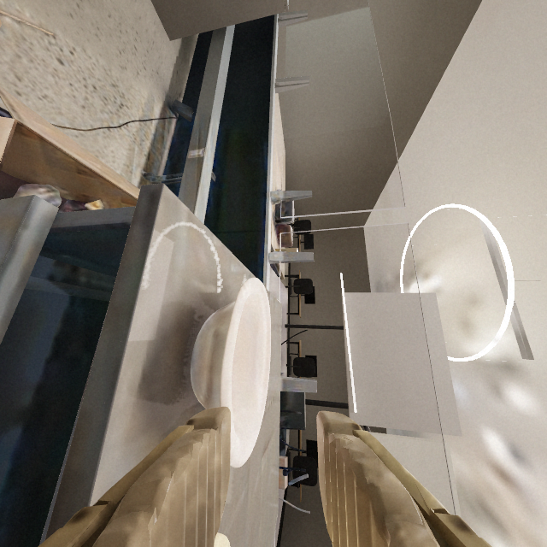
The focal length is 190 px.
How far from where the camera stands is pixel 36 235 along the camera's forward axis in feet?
0.514

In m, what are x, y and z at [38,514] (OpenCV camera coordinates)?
(-0.284, 0.290, 0.232)

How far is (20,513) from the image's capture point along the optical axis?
218mm

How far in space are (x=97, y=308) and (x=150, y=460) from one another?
1.153 feet

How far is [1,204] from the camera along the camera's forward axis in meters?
0.158

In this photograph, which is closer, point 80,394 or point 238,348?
point 238,348

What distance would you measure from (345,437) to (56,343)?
364 mm

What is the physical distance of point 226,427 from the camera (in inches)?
2.66

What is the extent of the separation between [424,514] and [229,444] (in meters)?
0.059

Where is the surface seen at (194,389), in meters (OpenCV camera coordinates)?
(-0.061, 0.089, 0.148)

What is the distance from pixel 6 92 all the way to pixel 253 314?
0.732m

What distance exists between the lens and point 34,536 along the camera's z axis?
22.9 centimetres

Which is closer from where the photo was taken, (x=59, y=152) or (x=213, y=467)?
(x=213, y=467)

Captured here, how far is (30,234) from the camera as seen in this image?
153 millimetres

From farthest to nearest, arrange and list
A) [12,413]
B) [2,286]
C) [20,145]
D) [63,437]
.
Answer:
[20,145]
[63,437]
[12,413]
[2,286]

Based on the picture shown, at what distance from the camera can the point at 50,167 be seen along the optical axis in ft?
1.757

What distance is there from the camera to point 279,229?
4.647 ft

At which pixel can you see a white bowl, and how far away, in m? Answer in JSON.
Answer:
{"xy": [242, 389], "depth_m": 0.209}
